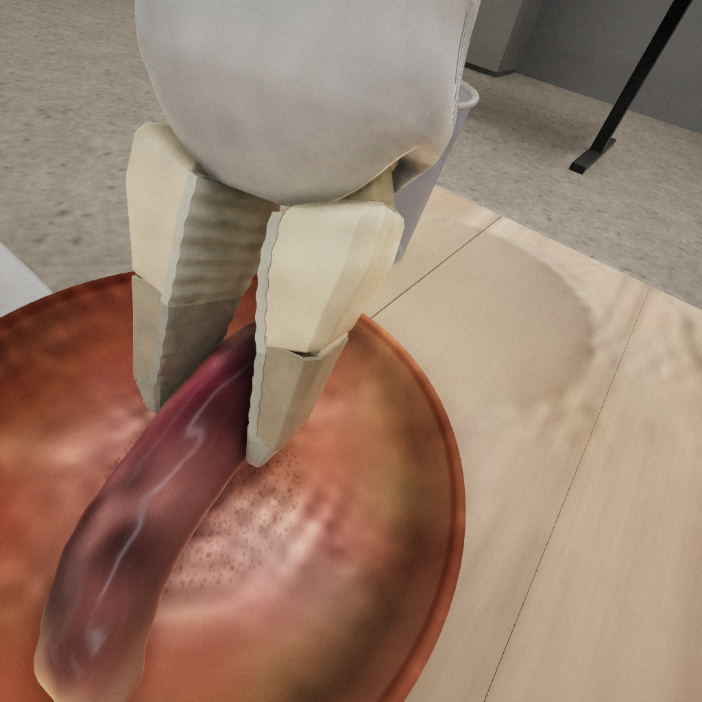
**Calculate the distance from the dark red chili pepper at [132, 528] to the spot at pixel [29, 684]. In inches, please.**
2.4

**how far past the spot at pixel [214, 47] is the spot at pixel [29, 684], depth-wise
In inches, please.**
1.2

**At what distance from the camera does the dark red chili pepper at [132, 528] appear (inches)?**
4.5

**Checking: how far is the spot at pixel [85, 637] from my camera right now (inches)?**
3.9

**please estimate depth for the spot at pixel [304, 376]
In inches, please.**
4.9

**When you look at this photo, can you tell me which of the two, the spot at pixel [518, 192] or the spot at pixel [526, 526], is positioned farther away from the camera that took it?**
spot at pixel [518, 192]

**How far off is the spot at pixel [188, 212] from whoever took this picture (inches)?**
4.6

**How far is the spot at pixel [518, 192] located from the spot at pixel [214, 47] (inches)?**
70.9

